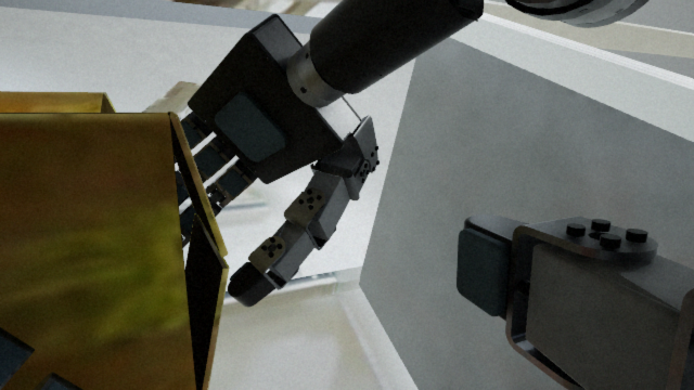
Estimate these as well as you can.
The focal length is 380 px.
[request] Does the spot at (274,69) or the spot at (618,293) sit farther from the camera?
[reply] the spot at (274,69)
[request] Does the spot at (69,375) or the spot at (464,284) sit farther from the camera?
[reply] the spot at (69,375)
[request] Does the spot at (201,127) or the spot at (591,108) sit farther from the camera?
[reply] the spot at (201,127)
